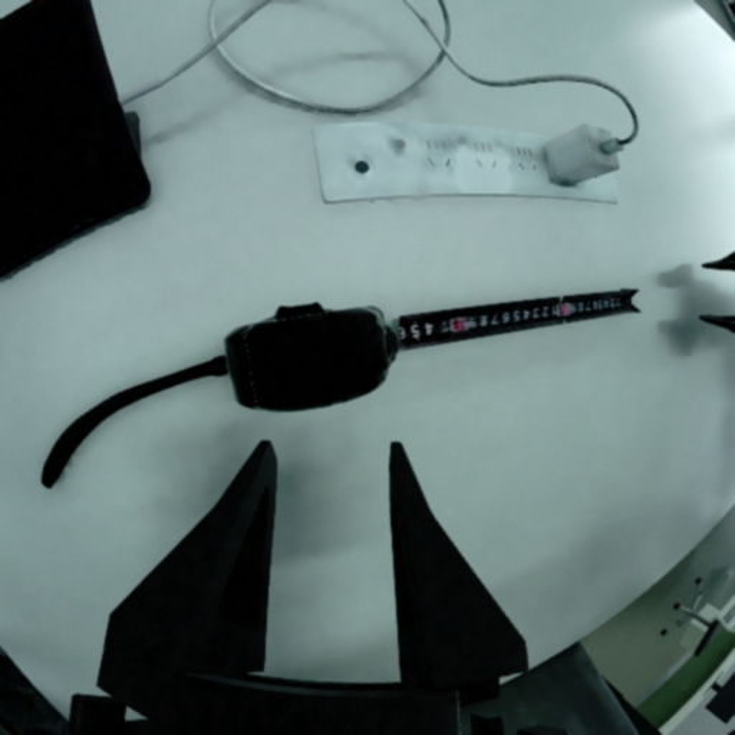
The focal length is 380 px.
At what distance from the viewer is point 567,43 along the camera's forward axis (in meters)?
0.26

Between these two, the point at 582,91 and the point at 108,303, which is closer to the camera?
the point at 108,303

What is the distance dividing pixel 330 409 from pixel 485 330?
0.12m

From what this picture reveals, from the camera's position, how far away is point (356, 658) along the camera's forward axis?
0.941 feet

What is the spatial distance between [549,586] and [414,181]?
1.385ft

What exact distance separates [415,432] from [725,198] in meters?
0.64

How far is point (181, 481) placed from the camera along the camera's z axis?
0.750ft

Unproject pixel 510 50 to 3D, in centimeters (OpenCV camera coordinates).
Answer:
(13.3, -29.5, 24.7)

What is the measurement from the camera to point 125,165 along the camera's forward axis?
0.544 feet

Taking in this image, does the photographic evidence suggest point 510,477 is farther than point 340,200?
Yes

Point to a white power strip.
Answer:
(521, 164)

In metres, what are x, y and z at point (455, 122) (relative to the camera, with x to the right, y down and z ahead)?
(0.068, -0.189, 0.244)

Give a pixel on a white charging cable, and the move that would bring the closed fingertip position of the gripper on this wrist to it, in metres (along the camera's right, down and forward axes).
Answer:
[458, 65], offset (0.071, -0.225, 0.062)

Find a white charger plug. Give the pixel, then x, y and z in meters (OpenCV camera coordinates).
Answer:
[593,150], at (0.169, -0.163, 0.215)

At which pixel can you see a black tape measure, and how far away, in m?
(283, 362), 0.155 m

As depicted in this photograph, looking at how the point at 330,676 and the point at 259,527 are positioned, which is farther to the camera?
the point at 330,676

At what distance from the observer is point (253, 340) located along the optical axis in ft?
0.52

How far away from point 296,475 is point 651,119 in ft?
1.83

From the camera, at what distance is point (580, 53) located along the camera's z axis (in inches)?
10.52

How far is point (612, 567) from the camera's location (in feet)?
1.22

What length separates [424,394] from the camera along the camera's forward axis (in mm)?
265
